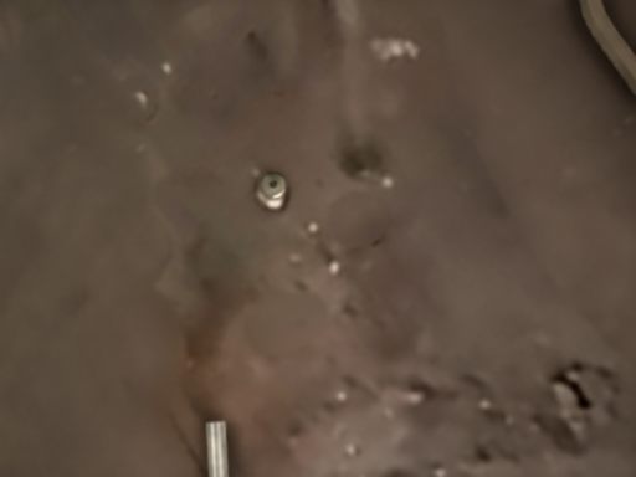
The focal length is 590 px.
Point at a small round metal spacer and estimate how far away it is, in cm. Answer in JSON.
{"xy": [280, 180], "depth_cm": 30.5}
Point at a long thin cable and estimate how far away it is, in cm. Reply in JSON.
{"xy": [621, 56], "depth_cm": 30.2}
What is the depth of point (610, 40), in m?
0.30
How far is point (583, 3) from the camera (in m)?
0.31
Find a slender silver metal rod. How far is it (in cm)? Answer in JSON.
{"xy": [218, 465], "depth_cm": 27.4}
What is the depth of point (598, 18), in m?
0.30
